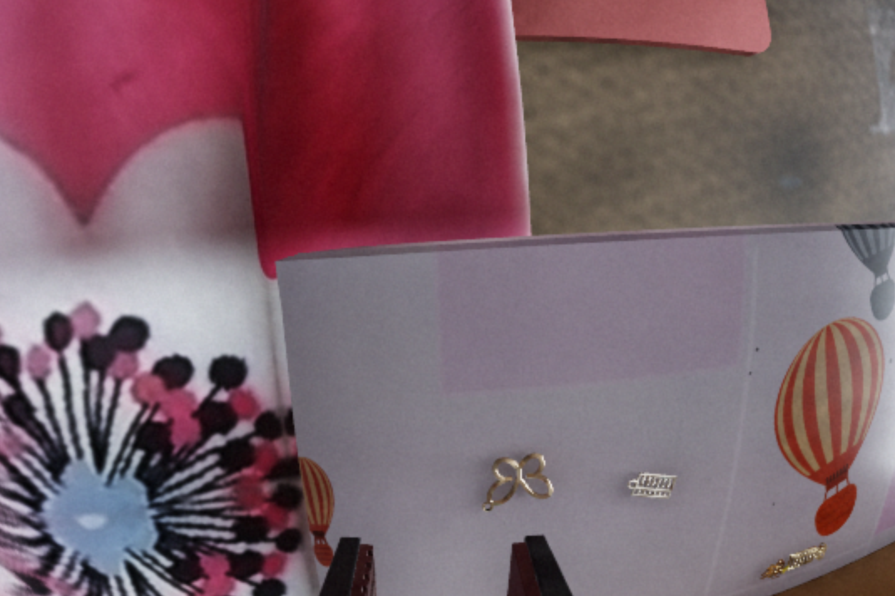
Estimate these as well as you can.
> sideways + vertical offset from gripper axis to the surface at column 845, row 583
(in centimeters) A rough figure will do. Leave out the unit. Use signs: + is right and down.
[18, 7]
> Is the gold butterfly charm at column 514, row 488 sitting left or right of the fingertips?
right
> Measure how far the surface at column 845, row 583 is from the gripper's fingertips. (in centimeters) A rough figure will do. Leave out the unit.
20
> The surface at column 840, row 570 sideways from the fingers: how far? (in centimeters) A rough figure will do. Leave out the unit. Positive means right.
18
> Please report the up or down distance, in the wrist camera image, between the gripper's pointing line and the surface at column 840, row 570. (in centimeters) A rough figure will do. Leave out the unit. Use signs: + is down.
7
